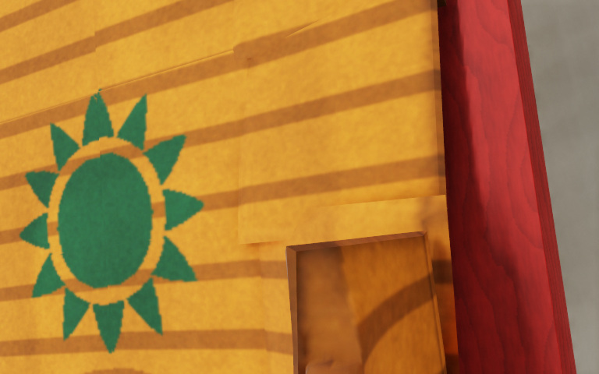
The camera is separated from the spot at pixel (453, 356) by 18.0 cm.
The camera is separated from the spot at pixel (483, 19) by 21.2 cm.
The camera is separated from the spot at pixel (232, 339) by 25.3 cm.
The camera is separated from the spot at pixel (525, 142) by 20.4 cm.
The camera is separated from the spot at pixel (339, 257) by 13.9 cm.
The camera is separated from the spot at pixel (510, 233) by 20.5 cm.
